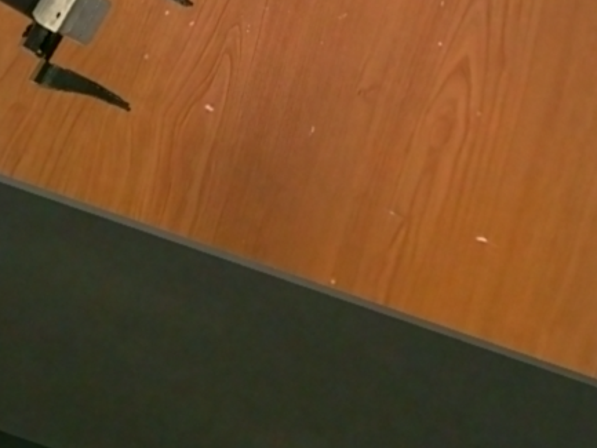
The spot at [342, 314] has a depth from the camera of 277 cm.
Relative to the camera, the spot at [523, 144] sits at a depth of 371 cm.
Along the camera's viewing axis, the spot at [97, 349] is 320 cm out.
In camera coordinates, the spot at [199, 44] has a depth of 372 cm.
